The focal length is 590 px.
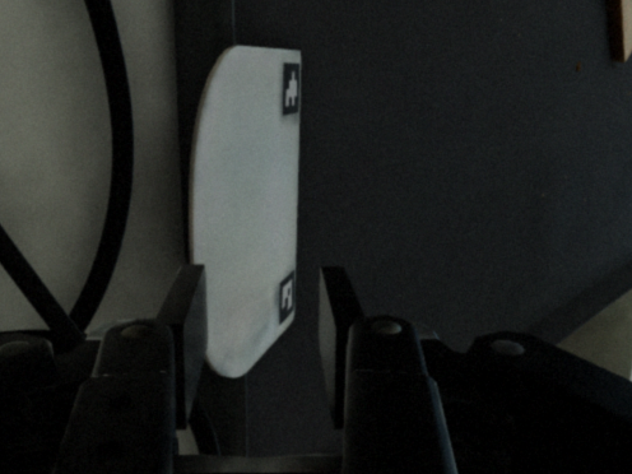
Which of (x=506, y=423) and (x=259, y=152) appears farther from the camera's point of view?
(x=259, y=152)

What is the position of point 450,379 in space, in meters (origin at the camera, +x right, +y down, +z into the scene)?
(0.021, 0.023, 0.097)

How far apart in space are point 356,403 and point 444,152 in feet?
0.940

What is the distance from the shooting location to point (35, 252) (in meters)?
0.182

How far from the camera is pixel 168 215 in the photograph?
217 millimetres

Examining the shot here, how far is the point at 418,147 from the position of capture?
12.69 inches

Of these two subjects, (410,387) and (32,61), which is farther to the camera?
(32,61)

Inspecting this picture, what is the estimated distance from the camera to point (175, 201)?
21.7 cm

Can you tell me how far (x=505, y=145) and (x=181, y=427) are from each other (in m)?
0.334

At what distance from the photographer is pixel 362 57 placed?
0.897 feet

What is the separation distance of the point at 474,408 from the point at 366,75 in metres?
0.209

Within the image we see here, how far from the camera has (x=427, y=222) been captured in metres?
0.345

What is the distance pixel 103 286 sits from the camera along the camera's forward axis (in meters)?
0.173

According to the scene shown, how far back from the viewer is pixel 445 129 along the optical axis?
0.338 metres

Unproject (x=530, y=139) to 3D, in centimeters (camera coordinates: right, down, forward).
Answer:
(14.7, -6.7, 42.2)

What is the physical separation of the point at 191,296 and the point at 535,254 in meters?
0.402

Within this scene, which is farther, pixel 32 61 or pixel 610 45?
pixel 610 45
